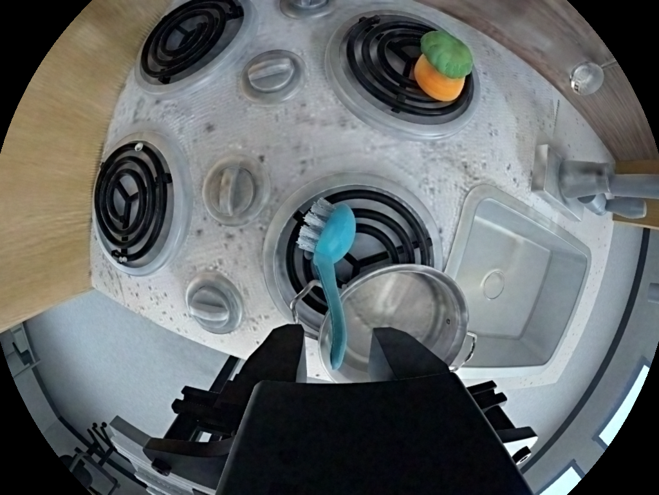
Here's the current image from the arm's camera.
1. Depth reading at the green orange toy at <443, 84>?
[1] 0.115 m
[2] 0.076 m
1
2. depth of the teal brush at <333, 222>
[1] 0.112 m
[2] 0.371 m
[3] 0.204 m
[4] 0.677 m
1
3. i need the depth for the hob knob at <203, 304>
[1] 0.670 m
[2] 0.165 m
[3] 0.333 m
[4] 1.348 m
2
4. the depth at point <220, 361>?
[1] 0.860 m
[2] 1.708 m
1
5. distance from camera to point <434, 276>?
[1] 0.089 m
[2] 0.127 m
2
